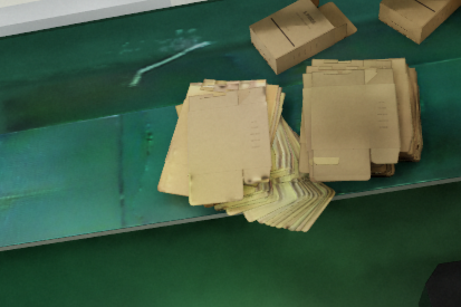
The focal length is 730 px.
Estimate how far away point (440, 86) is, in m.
2.25
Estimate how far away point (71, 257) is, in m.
2.93
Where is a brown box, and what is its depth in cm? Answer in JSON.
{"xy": [304, 32], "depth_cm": 233.9}
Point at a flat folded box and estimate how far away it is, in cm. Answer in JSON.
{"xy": [179, 162], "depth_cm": 218.0}
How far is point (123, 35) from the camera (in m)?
2.57
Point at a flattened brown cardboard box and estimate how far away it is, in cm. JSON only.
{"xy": [359, 98], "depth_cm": 217.4}
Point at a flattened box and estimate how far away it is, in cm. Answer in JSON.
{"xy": [224, 130], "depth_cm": 219.4}
